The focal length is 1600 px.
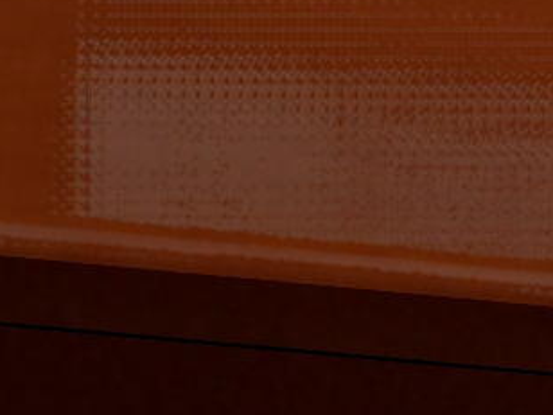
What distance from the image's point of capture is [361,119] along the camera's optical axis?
0.269 ft

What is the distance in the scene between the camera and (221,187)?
0.251 feet

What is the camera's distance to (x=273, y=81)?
0.277ft

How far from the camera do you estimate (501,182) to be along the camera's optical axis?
0.256 feet

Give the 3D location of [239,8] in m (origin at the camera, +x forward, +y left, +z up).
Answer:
(0.091, 0.002, 0.011)

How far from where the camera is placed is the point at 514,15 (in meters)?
0.092

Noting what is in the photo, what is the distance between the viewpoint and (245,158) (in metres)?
0.078

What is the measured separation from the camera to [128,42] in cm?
8.7

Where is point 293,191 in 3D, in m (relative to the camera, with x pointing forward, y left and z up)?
(0.077, -0.001, 0.001)

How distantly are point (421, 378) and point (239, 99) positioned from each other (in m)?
0.018

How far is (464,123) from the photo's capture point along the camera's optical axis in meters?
0.082

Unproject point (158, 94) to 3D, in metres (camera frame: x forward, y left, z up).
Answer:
(0.083, 0.006, 0.006)

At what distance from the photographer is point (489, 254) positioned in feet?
0.241
